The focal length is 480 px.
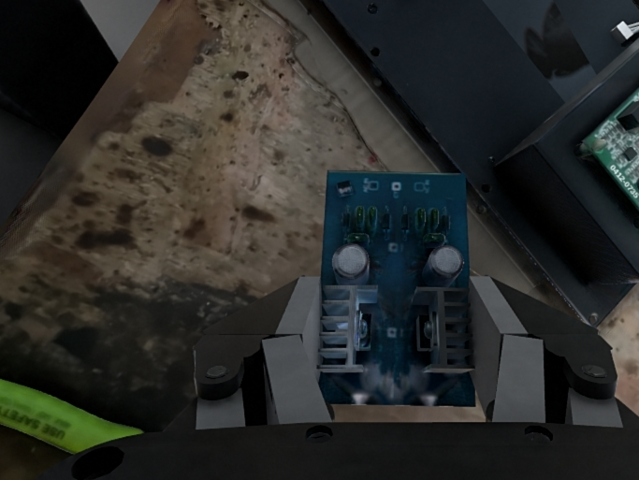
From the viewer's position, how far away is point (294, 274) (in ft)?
0.762

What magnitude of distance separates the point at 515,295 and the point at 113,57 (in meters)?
0.776

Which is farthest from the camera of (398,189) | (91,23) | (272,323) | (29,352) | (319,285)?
(91,23)

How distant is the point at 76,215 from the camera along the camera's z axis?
0.738 feet

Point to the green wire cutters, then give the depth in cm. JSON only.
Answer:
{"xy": [2, 397], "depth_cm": 19.8}

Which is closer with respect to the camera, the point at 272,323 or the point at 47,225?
the point at 272,323

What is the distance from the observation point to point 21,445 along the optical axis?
206 mm

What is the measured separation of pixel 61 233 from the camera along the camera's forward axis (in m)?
0.223

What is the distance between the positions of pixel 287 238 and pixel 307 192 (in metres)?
0.025

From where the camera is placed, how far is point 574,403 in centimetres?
8.3

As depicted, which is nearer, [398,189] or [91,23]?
[398,189]

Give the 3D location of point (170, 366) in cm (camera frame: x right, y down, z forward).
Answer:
(-6.3, 5.5, 21.8)

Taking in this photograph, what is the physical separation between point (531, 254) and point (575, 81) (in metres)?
0.099

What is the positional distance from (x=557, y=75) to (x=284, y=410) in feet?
0.779

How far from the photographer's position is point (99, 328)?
0.217 meters

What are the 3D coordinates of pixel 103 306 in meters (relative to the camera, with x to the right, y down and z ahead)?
(-0.091, 0.028, 0.219)

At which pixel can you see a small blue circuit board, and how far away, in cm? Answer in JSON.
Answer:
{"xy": [387, 227], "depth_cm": 16.4}

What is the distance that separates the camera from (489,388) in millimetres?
111

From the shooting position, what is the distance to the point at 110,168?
230mm
